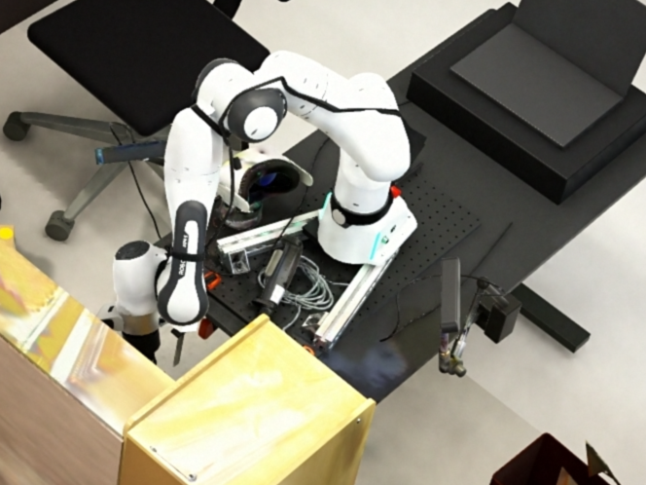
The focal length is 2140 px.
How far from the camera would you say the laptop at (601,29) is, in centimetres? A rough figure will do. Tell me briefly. The laptop at (601,29) sits about 486 centimeters away.
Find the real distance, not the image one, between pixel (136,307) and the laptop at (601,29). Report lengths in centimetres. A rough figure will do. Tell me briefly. Just about 133 centimeters.
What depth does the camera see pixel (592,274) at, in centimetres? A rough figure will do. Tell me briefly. It's roughly 565 centimeters from the lens.
